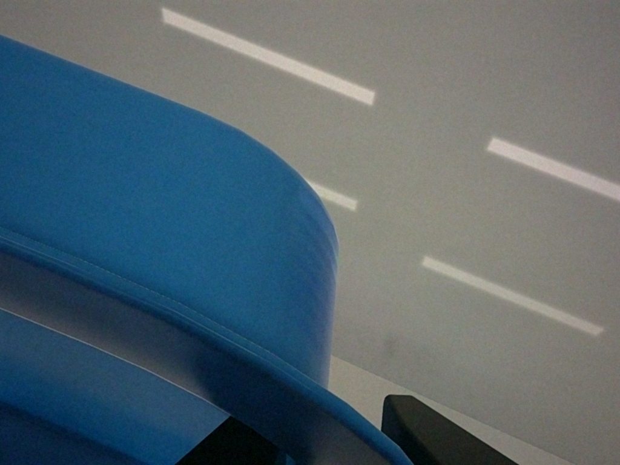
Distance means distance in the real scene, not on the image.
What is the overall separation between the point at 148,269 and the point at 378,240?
0.387m

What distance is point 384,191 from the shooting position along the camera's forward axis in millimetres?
453

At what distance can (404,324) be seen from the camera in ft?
1.482

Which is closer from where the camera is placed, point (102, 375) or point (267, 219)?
point (267, 219)

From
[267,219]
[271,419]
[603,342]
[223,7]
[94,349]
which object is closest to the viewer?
[271,419]

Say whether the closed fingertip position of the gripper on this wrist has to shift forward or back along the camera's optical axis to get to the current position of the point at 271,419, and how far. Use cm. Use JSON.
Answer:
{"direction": "back", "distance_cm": 4.7}

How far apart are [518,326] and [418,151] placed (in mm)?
123

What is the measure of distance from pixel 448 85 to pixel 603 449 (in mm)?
237

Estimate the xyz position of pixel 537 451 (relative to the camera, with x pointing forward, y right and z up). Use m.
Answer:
(0.432, 0.135, -0.130)

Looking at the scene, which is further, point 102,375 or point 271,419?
point 102,375

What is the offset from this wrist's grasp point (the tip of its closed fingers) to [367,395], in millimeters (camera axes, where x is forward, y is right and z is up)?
(321, 32, -67)

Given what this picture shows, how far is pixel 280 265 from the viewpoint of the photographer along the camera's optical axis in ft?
0.264

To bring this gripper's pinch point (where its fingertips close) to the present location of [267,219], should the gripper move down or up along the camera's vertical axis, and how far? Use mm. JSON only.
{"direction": "up", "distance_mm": 31}

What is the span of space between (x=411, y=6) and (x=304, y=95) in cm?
8.5

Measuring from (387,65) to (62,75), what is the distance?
38.2cm

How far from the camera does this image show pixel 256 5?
463mm

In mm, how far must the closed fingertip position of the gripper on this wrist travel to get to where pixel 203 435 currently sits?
115

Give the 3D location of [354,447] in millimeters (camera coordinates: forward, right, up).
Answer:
(63, 4, -18)

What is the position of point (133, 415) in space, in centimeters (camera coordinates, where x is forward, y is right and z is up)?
(22.7, -5.5, -5.7)

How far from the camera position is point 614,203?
0.435m

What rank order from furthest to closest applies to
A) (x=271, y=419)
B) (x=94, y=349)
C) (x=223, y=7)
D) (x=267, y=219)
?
(x=223, y=7) → (x=94, y=349) → (x=267, y=219) → (x=271, y=419)

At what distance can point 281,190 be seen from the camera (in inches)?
3.43

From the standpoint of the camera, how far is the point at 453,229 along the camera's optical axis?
0.447m

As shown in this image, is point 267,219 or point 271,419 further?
point 267,219

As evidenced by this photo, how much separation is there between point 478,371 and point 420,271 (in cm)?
7.0

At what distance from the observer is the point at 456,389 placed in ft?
1.468

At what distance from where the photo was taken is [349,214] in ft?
1.496
